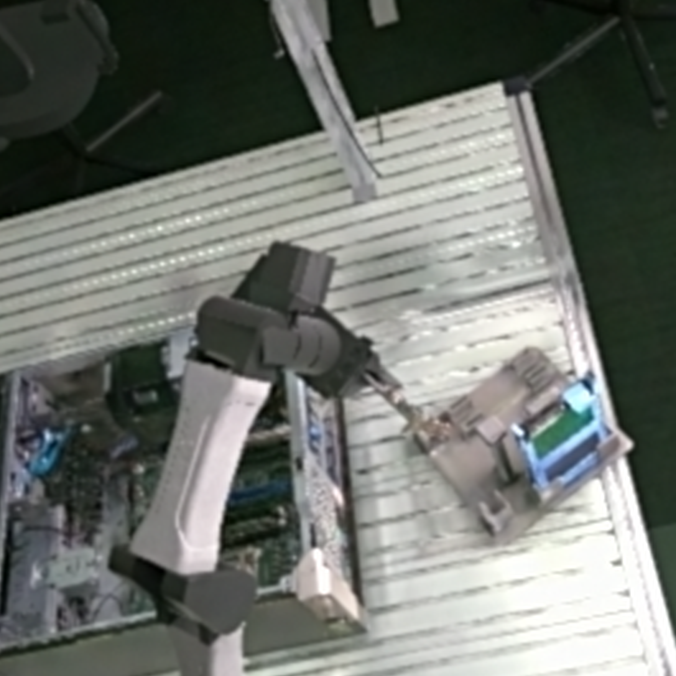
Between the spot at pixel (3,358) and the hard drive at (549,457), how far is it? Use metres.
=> 0.95
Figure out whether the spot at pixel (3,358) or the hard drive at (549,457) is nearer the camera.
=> hard drive at (549,457)
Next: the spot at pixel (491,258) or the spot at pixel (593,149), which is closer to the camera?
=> spot at pixel (491,258)
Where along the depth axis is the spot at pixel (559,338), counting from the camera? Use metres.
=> 1.39
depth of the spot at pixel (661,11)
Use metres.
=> 2.63
